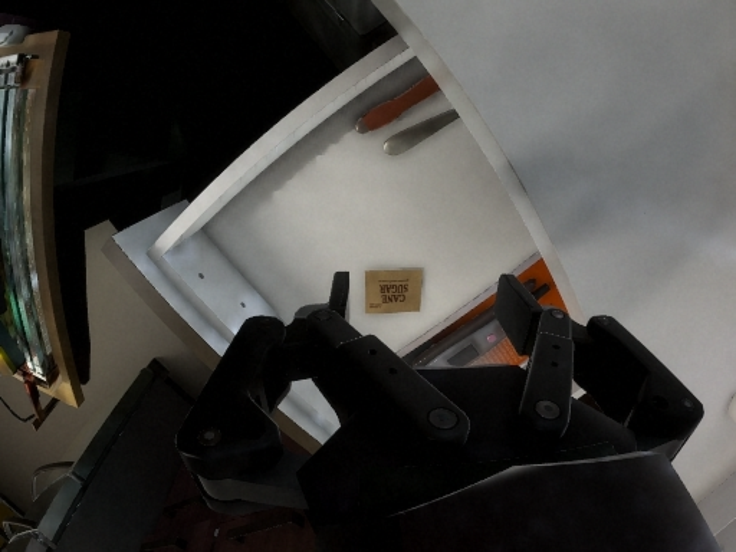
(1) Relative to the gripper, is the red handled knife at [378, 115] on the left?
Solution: Yes
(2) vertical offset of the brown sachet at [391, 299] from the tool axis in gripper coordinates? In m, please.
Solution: It's 0.106 meters down in the gripper's frame.
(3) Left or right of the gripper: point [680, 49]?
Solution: Easy: right.
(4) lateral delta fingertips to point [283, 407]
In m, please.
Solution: Maybe 0.105 meters left.
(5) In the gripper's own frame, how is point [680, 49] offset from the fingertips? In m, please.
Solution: You'd move 0.197 meters right, 0.159 meters up and 0.047 meters forward.
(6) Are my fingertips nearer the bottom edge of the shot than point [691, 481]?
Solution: No.
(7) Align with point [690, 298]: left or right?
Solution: Point [690, 298]? right.
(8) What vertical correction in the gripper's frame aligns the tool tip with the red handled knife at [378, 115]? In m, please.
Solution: The gripper should go 0.081 meters up.
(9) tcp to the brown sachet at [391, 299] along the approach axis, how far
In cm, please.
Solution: Looks like 18.5 centimeters.
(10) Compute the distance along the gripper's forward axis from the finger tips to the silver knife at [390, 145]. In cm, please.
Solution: 19.0 centimeters ahead.
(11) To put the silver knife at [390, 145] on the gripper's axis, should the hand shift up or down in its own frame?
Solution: Shift up.
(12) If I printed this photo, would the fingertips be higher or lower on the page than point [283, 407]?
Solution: In the photo, the fingertips appear higher than point [283, 407].
